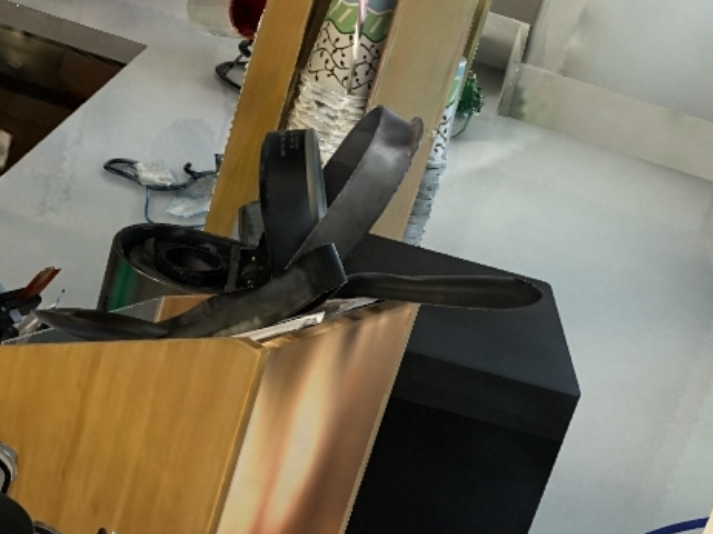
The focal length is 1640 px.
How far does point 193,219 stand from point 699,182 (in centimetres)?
119.7

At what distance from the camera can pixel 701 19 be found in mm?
2919

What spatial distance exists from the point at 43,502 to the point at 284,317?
7.08 inches

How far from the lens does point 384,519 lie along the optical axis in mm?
1157

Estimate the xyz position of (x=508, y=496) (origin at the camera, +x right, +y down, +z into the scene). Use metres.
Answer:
(0.107, 0.161, 1.150)

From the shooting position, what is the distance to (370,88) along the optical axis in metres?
1.69

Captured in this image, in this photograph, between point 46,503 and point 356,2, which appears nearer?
point 46,503

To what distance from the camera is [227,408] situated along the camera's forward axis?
86.7cm

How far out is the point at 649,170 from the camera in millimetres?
2944

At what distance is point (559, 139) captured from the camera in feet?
9.72

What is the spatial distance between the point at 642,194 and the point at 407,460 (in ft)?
5.68

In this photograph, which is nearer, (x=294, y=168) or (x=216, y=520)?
(x=216, y=520)

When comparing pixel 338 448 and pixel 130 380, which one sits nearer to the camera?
pixel 130 380

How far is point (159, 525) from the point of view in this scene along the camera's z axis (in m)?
0.91

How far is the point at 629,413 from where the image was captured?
6.348 ft

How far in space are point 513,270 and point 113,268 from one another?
1.14 m

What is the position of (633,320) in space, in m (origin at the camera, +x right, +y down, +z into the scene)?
(0.376, 0.073, 2.221)
